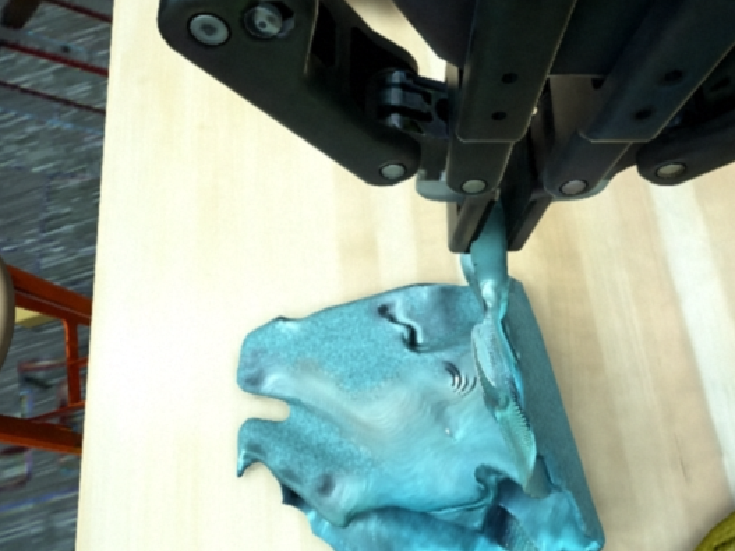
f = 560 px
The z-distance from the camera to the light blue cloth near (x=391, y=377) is 344 mm.
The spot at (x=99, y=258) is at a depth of 411 mm.
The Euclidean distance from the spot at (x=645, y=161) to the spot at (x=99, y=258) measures 390 mm.
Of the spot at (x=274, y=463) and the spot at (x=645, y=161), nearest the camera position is the spot at (x=645, y=161).
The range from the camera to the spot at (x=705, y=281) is 357 mm.
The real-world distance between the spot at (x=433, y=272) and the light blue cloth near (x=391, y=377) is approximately 79 mm.
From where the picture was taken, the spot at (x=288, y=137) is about 427 mm away.
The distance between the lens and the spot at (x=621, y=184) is 384 mm.
